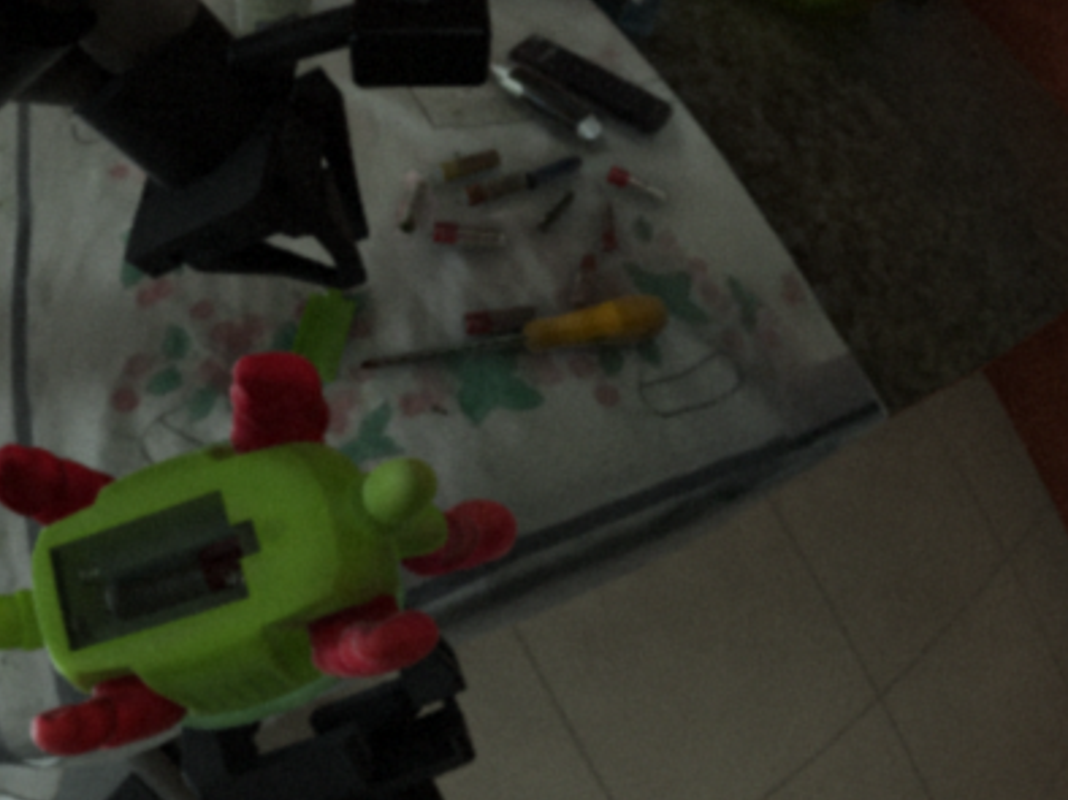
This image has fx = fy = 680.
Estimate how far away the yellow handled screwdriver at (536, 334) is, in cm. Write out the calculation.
Physical size ≈ 19.7 cm
Endpoints: (360, 364), (669, 312)
Size in pixels = √((669 - 360)² + (364 - 312)²) = 313 px
Distance from the camera = focal length · physical size / size in pixels = 680 · 19.7 / 313 = 42.8 cm
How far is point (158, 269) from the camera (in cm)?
21.3
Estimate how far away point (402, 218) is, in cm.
44.9
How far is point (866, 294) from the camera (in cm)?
53.1
